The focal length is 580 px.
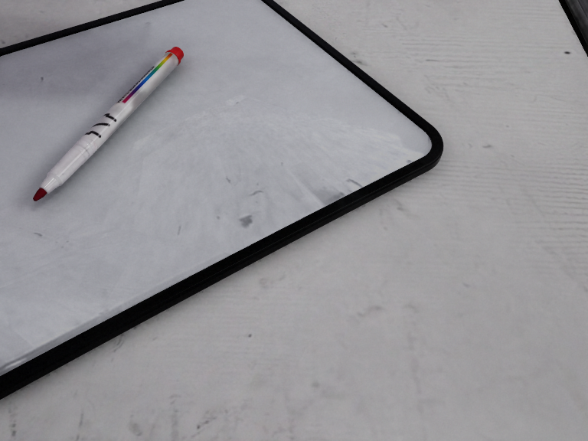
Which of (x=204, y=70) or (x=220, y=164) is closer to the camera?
(x=220, y=164)

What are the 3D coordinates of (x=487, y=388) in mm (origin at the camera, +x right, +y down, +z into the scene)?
(75, 65, 224)

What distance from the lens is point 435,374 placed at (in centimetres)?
22.7

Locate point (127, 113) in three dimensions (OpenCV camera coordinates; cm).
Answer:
(-8.7, -5.6, 30.2)

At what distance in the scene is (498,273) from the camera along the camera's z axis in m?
0.26

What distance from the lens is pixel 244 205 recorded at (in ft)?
0.90

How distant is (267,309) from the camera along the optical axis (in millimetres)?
243

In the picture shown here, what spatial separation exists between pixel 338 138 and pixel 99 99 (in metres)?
0.13

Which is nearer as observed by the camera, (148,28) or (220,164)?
(220,164)

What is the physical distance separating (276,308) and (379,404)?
0.188ft

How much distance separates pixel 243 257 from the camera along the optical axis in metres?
0.25

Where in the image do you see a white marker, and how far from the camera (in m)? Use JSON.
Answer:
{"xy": [128, 99], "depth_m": 0.304}

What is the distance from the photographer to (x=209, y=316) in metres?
0.24

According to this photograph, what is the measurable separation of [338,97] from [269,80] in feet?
0.14

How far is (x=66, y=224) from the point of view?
0.26 meters

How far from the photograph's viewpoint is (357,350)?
232 millimetres

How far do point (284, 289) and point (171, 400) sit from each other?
65mm

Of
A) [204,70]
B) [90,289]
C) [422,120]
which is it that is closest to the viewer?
[90,289]
